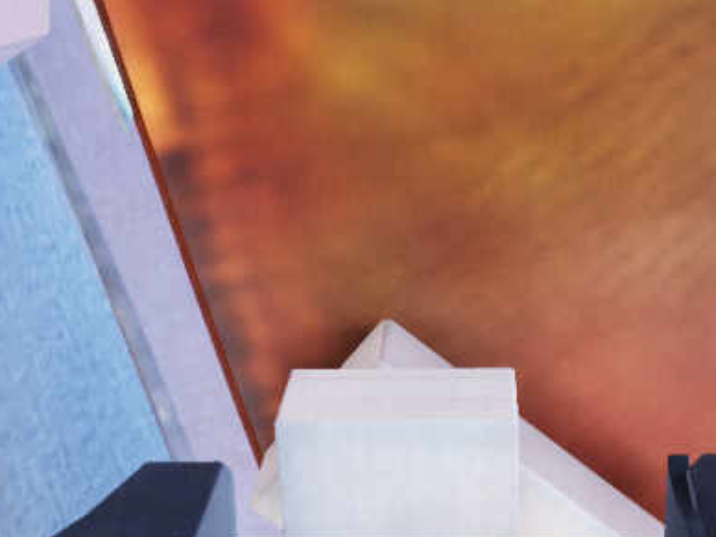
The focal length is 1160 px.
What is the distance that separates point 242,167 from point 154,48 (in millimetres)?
19

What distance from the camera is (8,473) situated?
37.2cm

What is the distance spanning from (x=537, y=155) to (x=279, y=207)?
36 millimetres

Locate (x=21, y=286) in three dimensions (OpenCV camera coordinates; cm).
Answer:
(-11.1, 0.6, 39.7)

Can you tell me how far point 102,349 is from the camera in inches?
17.30

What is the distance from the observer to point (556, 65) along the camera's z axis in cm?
15.1

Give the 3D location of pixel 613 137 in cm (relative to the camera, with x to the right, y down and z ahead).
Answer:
(3.4, -1.8, 15.4)

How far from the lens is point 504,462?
0.139 metres

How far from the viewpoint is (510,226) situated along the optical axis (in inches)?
6.29

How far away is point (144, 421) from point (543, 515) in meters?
0.321

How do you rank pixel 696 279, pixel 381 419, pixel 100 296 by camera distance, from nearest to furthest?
pixel 381 419, pixel 696 279, pixel 100 296

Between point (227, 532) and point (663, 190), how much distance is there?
0.073 metres

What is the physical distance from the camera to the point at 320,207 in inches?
6.35

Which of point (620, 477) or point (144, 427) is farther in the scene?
point (144, 427)

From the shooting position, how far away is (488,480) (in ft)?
0.459

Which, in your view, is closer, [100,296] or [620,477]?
[620,477]

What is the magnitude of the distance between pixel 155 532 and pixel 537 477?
0.058 metres

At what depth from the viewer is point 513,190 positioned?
0.518 ft

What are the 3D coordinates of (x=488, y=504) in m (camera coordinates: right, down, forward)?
(0.016, 0.029, 0.141)

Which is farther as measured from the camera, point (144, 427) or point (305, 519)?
point (144, 427)

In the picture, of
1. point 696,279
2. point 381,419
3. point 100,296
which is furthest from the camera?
point 100,296

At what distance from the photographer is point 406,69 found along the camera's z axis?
15.3 cm

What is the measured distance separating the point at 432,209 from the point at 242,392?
40 millimetres
